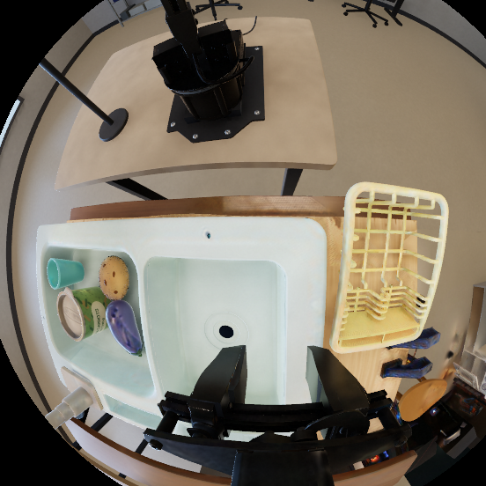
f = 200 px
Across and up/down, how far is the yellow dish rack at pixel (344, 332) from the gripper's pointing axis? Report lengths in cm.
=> 7.5 centimeters right, 3.3 centimeters down
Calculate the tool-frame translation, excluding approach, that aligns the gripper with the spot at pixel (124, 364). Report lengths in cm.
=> 20.3 centimeters left, 10.3 centimeters down
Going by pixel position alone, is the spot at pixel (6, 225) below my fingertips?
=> no
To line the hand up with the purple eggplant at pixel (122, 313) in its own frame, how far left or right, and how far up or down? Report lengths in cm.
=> 16.9 centimeters left, 1.5 centimeters down
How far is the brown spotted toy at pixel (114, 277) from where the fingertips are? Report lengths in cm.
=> approx 19.7 centimeters
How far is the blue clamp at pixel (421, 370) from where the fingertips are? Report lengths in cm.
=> approx 24.5 centimeters
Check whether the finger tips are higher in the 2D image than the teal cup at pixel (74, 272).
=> no
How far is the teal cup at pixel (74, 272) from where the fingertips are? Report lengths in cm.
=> approx 28.7 centimeters
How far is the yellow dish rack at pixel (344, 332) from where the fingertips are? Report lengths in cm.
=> approx 12.0 centimeters
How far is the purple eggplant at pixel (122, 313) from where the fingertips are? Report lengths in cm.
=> approx 18.2 centimeters
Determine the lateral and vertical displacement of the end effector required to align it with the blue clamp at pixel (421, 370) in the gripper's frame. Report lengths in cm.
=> 20.3 centimeters right, 11.5 centimeters down
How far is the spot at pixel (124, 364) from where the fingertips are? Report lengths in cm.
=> approx 24.0 centimeters
